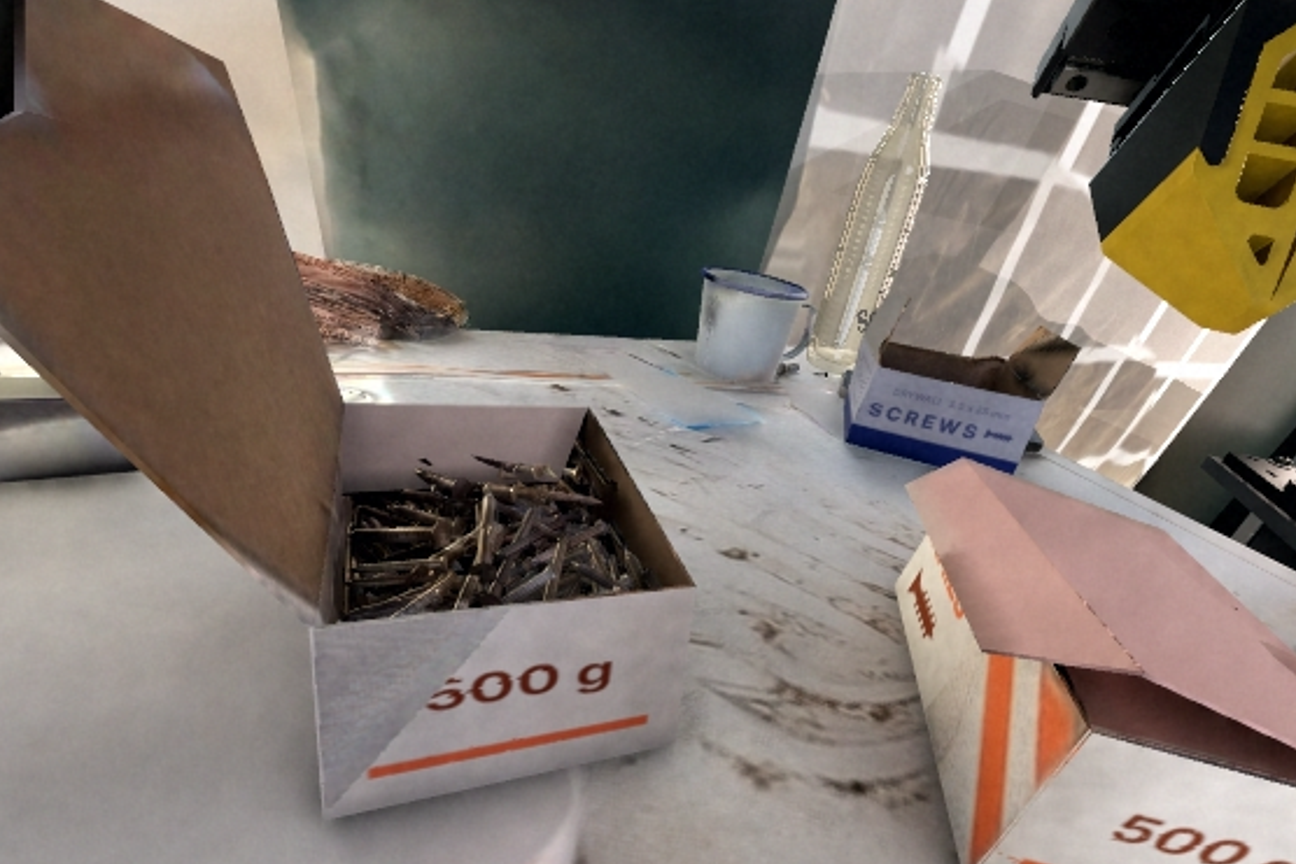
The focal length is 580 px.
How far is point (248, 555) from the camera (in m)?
0.097
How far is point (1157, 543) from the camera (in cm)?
20.5
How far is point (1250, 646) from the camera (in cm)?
15.2
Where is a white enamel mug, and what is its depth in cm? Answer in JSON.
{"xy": [735, 310], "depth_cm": 45.0}
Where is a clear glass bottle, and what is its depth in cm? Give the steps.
Pixel: (889, 189)
Edges: (846, 211), (911, 234)
Size in pixels = sqrt((911 - 846)**2 + (234 - 211)**2) = 69 px
True size ~ 5.9 cm
Distance from the camera = focal length * true size / size in pixels = 580 * 5.9 / 69 = 49.6 cm
